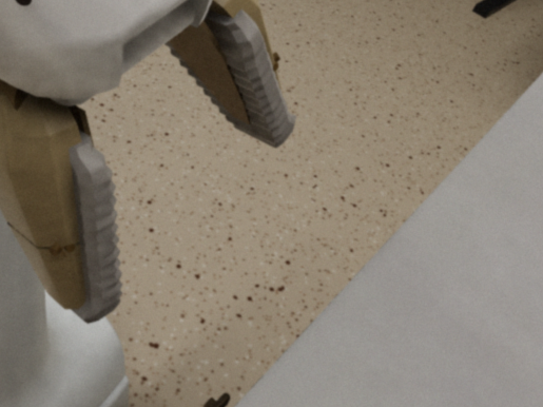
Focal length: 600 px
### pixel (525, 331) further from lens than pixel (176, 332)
no

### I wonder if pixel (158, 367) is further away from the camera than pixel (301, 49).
no

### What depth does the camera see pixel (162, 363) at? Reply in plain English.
Pixel (162, 363) has a depth from the camera of 1140mm.

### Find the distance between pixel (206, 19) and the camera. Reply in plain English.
From the lens, pixel (206, 19) is about 198mm away.

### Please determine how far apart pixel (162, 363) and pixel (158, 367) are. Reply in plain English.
The 3D distance between pixel (162, 363) and pixel (158, 367) comes to 12mm.

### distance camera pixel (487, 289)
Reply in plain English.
Pixel (487, 289) sits 241mm from the camera.

